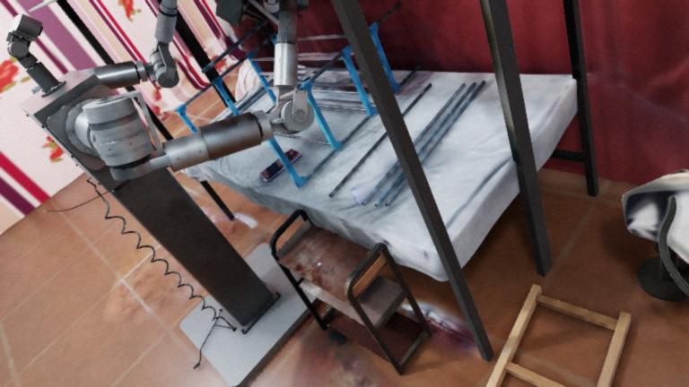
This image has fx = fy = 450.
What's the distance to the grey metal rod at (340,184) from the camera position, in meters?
Roughly 1.33 m.
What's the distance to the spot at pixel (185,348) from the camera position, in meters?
Roughly 1.77 m.
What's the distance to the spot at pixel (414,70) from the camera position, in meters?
Roughly 1.68 m.
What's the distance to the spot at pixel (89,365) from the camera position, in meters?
Roughly 1.93 m.
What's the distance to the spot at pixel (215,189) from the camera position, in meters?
Roughly 2.63 m.
